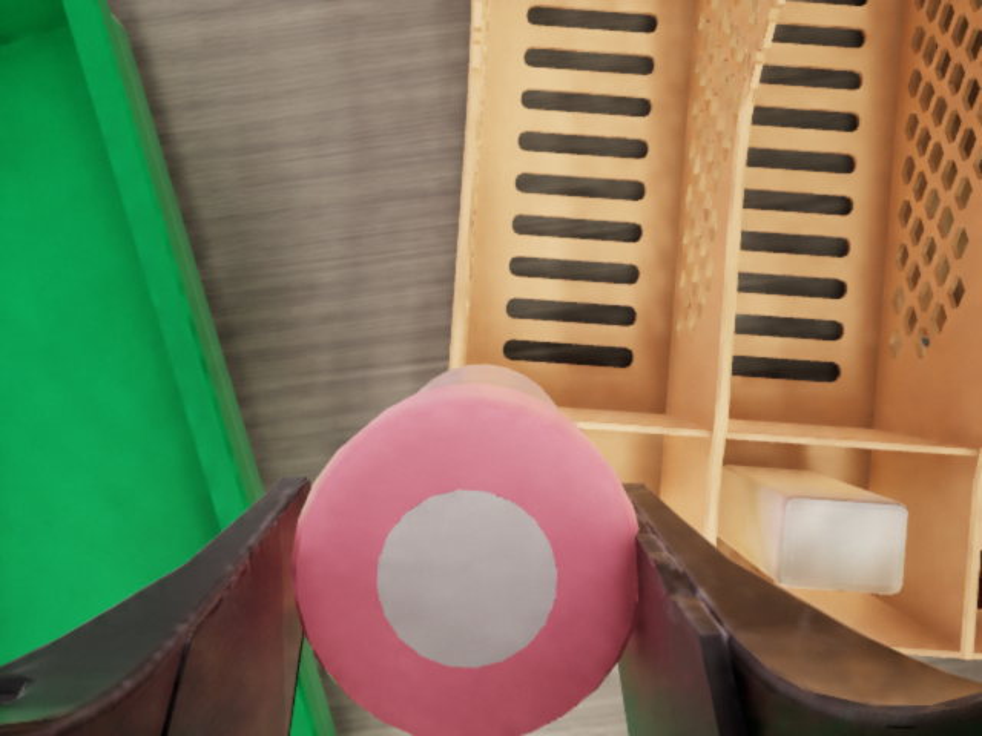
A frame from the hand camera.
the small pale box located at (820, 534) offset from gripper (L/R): 101 millimeters right.
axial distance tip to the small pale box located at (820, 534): 67 millimeters.
